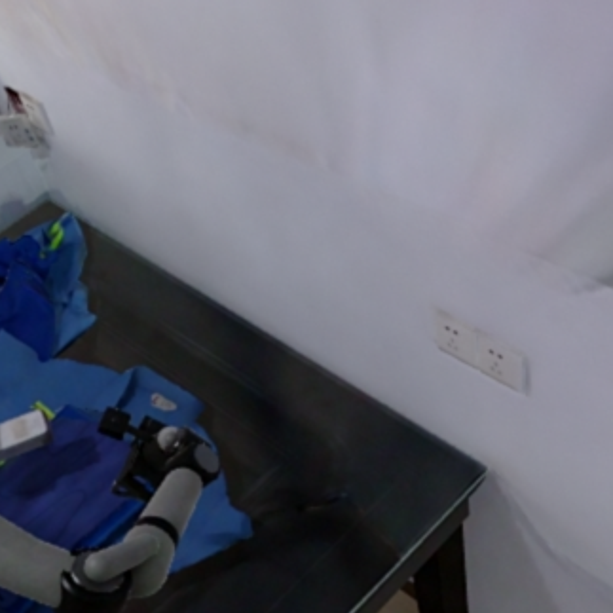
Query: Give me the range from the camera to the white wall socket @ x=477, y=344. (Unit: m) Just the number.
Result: 1.56
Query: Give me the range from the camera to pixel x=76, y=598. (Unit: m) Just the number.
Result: 1.13
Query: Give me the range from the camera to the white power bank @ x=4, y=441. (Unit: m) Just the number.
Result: 1.78
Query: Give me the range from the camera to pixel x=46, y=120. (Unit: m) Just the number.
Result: 2.28
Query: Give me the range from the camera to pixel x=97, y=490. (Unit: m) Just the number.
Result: 1.83
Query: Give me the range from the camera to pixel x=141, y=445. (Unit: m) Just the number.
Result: 1.55
